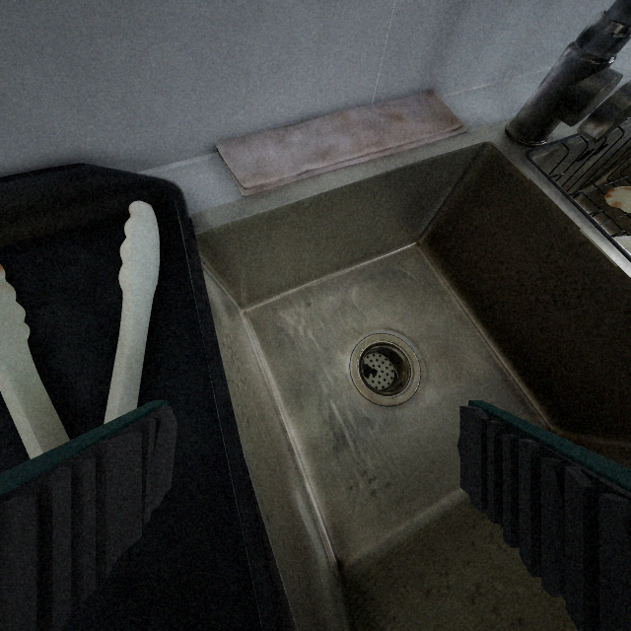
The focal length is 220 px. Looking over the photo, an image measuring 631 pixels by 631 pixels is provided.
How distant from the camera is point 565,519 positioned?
3.6cm

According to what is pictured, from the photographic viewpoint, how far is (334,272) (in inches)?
15.43

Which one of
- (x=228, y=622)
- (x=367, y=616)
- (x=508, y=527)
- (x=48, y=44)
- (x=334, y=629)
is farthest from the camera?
(x=367, y=616)

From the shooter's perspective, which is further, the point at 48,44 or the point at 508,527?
the point at 48,44

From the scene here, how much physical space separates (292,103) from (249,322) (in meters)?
0.276

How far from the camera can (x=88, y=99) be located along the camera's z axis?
16.9 centimetres

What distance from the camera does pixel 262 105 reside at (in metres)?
0.218

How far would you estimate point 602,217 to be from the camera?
447mm

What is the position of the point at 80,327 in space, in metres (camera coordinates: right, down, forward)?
(-0.176, 0.009, 0.167)

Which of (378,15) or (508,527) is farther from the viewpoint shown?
(378,15)

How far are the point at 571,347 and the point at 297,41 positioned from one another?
1.406 ft

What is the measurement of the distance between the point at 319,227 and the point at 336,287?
133mm

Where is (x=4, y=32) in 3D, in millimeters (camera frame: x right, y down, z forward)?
(-185, -169, 133)

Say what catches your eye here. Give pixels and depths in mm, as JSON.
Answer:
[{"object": "grey tap", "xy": [599, 36], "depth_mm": 192}, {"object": "sink drain", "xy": [409, 390], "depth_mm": 339}, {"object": "strainer basket", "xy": [385, 382], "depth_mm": 386}, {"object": "pink cloth", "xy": [360, 126], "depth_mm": 252}, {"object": "black wire rack", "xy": [542, 146], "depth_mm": 259}]

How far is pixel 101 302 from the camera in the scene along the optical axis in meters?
0.174

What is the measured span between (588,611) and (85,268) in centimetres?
28.7

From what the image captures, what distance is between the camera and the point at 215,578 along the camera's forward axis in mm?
120

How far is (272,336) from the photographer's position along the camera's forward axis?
0.354 m
